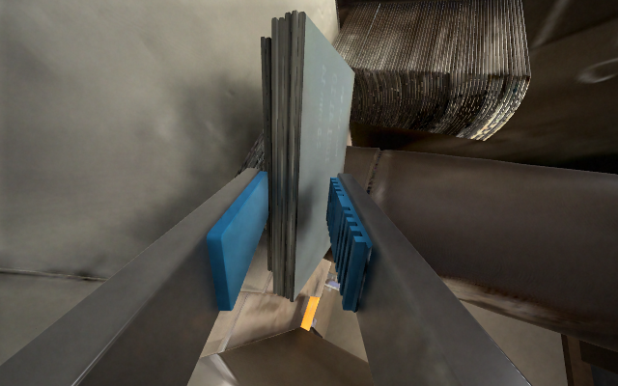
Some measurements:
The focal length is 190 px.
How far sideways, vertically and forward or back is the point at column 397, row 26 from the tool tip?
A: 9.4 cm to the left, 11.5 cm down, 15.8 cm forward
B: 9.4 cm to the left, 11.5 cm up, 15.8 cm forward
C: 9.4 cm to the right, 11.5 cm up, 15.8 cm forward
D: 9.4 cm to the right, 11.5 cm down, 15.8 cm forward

C

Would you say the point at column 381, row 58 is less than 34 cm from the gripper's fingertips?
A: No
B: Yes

B

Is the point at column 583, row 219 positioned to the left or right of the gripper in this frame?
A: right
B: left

A

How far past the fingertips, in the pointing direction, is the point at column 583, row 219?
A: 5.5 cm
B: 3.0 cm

B

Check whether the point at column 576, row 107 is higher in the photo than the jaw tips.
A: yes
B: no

A

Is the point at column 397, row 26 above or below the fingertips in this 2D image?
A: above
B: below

A

